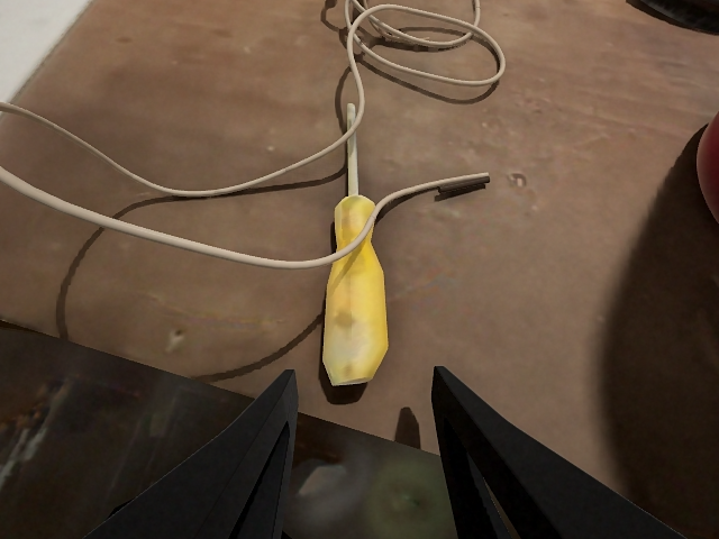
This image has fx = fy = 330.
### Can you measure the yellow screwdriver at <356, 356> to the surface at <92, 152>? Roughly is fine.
About 12 cm

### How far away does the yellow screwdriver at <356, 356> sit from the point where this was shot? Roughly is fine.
About 11 cm

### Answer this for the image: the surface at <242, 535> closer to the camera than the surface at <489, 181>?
Yep

